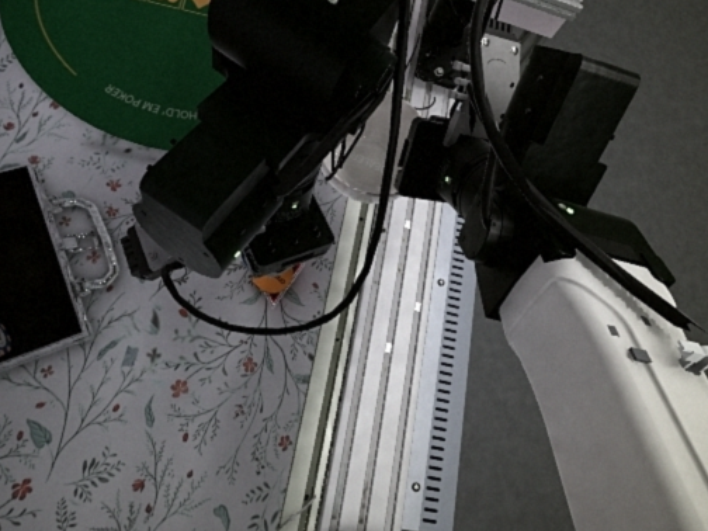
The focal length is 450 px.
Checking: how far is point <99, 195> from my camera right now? The depth is 52.6 cm.
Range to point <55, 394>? About 45.5 cm from the camera.
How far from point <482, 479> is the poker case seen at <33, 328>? Roughly 119.5 cm.
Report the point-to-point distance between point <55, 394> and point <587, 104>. Close to 52.7 cm.
